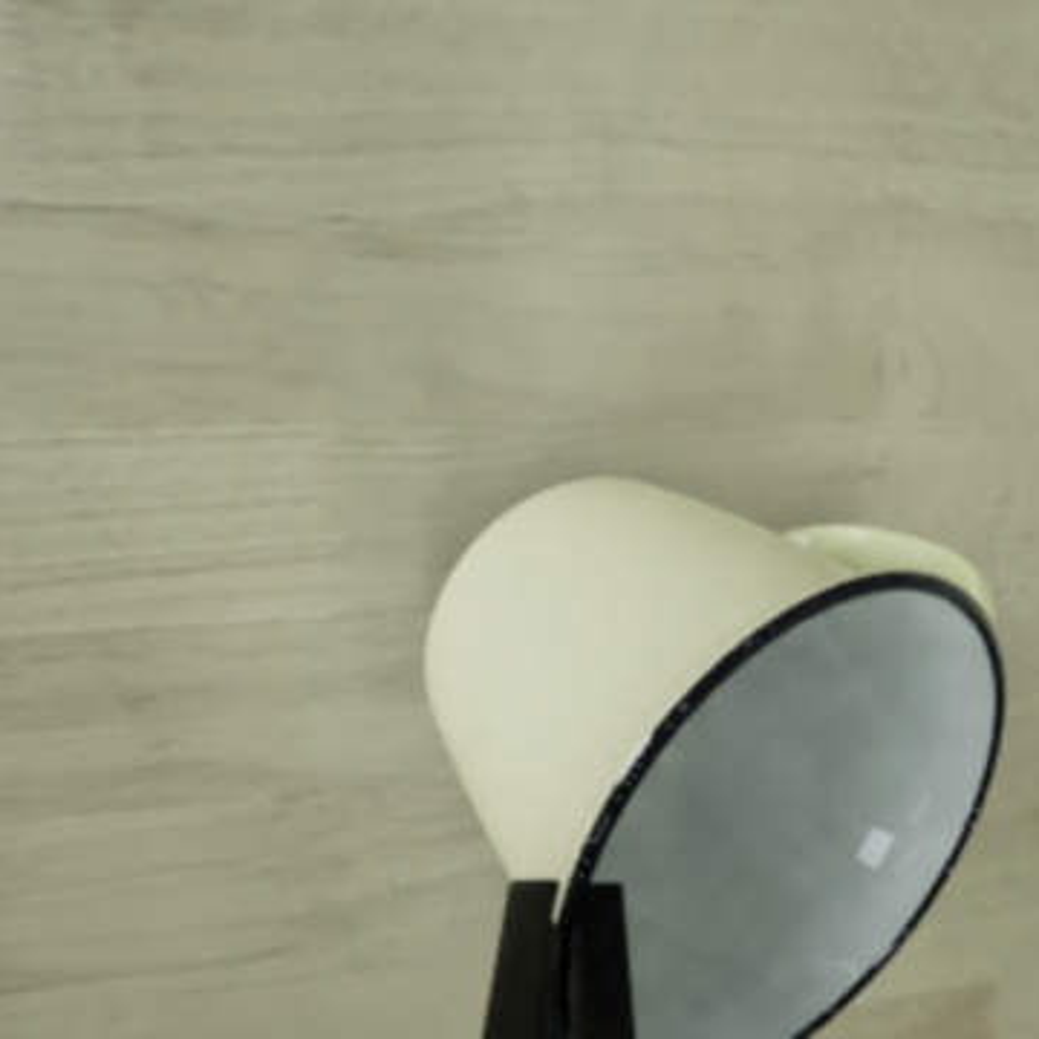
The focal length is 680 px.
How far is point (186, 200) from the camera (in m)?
0.16
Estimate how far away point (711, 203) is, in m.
0.18
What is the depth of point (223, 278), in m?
0.16
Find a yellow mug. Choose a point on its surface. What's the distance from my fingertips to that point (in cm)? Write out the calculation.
Where the fingertips would meet: pixel (569, 938), depth ~ 9.7 cm
Yellow mug: pixel (708, 757), depth ~ 17.8 cm
Forward = object depth - fingertip depth = 17.8 - 9.7 = 8.1 cm
Right of the fingertips ~ 3.4 cm
Down from the fingertips ~ 0.3 cm
Distance = sqrt(forward**2 + right**2 + down**2) = sqrt(8.1**2 + 3.4**2 + 0.3**2) = 8.8 cm
